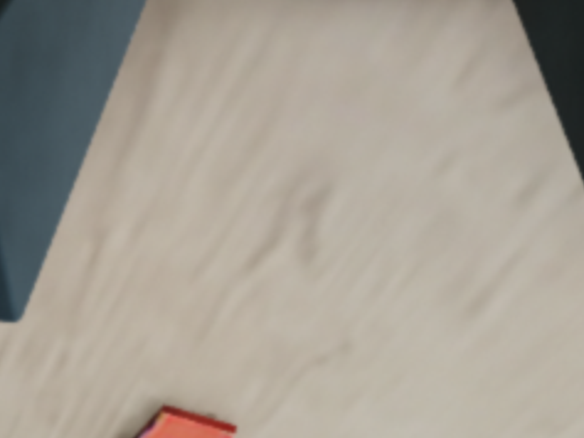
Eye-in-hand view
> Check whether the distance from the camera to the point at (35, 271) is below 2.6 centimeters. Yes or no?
No
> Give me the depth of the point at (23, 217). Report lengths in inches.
2.4 inches
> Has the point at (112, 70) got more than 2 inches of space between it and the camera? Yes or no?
Yes
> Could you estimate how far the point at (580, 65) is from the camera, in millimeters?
78 millimeters
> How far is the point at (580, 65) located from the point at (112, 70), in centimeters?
4.2 centimeters
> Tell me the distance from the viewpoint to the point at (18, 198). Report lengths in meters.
0.060 meters
